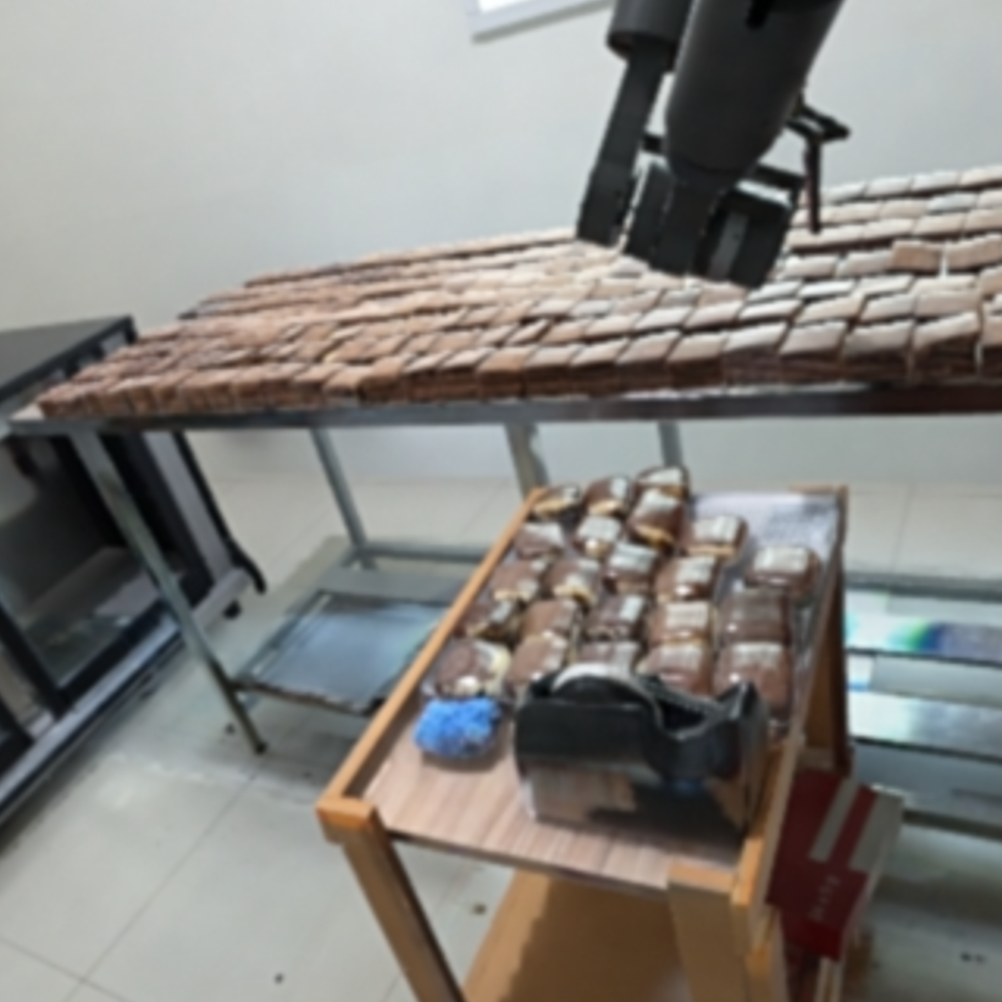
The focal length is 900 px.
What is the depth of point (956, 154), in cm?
178.0
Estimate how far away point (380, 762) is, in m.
0.801
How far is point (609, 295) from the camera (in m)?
1.184
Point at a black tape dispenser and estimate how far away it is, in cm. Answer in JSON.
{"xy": [602, 756], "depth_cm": 64.7}
